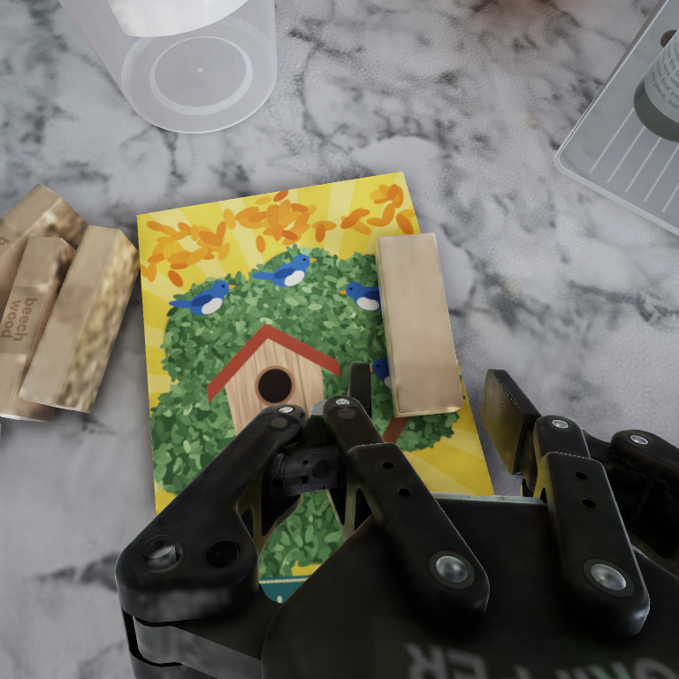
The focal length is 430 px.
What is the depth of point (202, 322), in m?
0.186
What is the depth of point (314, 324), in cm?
18.6
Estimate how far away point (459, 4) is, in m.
0.257
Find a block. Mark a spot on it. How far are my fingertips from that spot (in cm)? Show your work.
Where the fingertips would meet: at (423, 385), depth ≈ 16.9 cm
Block: at (79, 339), depth ≈ 16.6 cm
Forward = object depth - fingertip depth = 16.6 - 16.9 = -0.3 cm
Right of the fingertips ≈ -13.4 cm
Down from the fingertips ≈ -1.8 cm
Distance = √(forward² + right² + down²) = √((-0.3)² + (-13.4)² + (-1.8)²) = 13.5 cm
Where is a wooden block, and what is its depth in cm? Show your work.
Pixel: (398, 256)
Edge pixels: (408, 234), (429, 414)
Size in pixels = √((429 - 408)² + (414 - 234)²) = 181 px
Actual size ≈ 7.6 cm
Depth = focal length · actual size / size in pixels = 430 · 7.6 / 181 = 18.1 cm
